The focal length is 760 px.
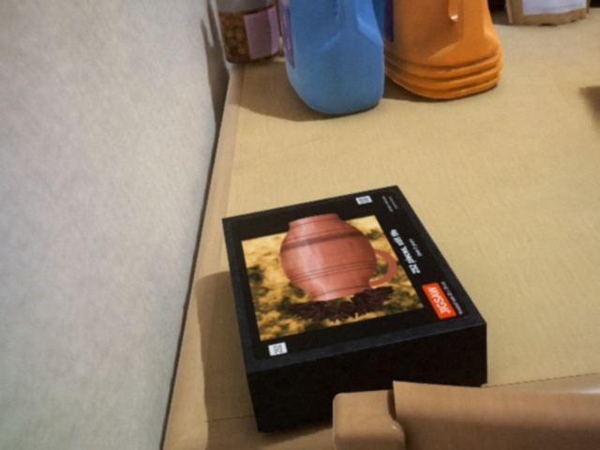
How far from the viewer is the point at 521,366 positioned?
0.49 m

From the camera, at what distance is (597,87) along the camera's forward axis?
0.88 meters

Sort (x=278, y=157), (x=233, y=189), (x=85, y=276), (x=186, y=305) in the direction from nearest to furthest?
(x=85, y=276) → (x=186, y=305) → (x=233, y=189) → (x=278, y=157)

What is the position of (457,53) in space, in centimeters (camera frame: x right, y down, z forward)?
(18.0, -19.5, 87.0)

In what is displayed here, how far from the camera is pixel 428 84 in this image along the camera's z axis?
0.90m

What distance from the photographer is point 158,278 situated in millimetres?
565

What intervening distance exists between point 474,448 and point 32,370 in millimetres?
188

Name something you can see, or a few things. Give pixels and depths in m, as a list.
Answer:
- blue detergent bottle [321, 61]: 0.865 m
- black box [326, 290]: 0.502 m

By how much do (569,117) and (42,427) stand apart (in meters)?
0.67

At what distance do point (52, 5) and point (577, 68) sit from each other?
0.72 metres

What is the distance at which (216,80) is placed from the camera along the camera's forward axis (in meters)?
1.11

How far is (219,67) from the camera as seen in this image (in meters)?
1.18

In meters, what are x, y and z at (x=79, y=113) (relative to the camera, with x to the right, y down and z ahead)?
(-0.122, -0.061, 0.422)

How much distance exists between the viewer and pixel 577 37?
41.29 inches

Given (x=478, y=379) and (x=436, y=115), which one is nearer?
(x=478, y=379)

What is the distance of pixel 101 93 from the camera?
474 mm

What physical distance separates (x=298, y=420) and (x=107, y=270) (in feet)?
0.48

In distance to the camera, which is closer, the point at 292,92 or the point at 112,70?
the point at 112,70
